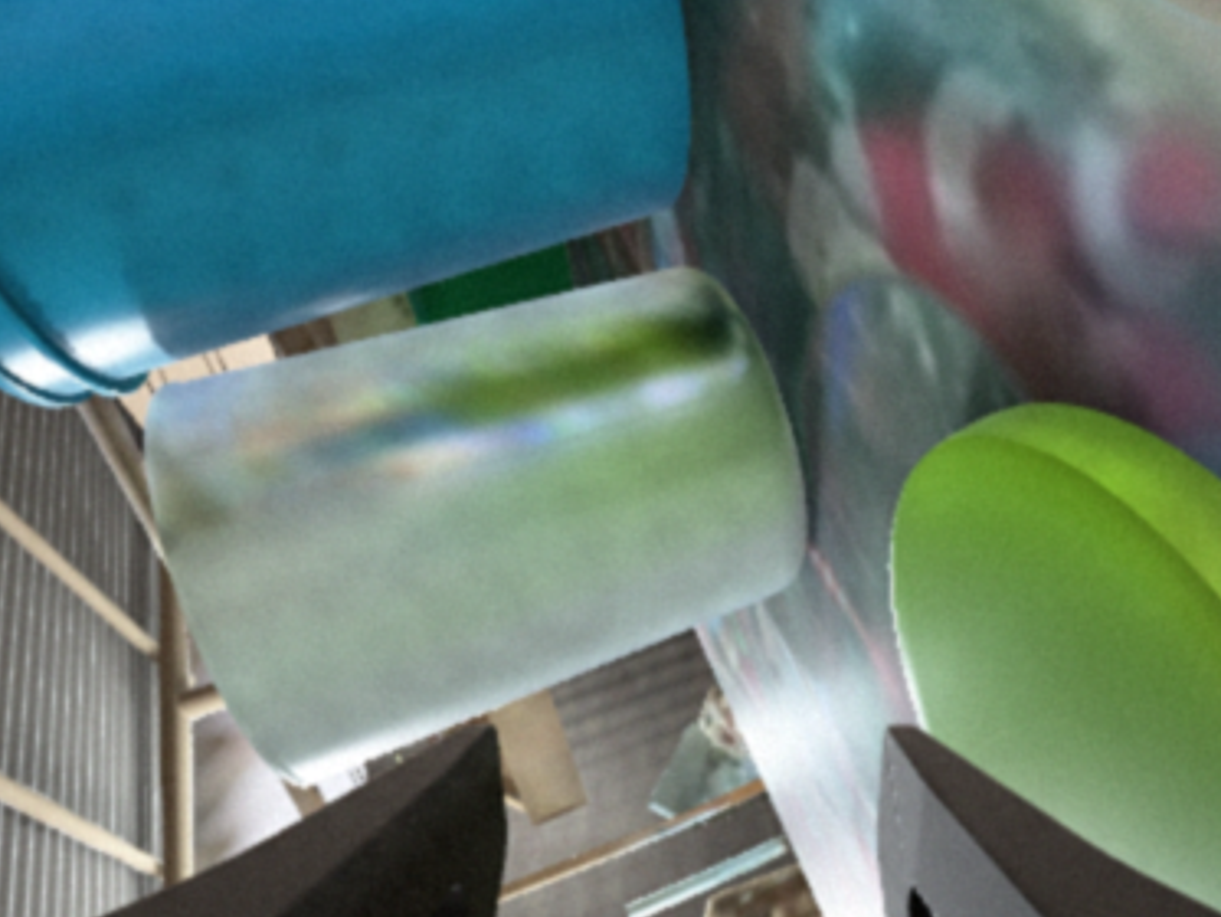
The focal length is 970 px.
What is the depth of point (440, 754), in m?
0.078
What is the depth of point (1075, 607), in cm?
15.2
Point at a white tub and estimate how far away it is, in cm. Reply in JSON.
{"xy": [387, 591], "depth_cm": 26.3}
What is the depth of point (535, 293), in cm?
61.5
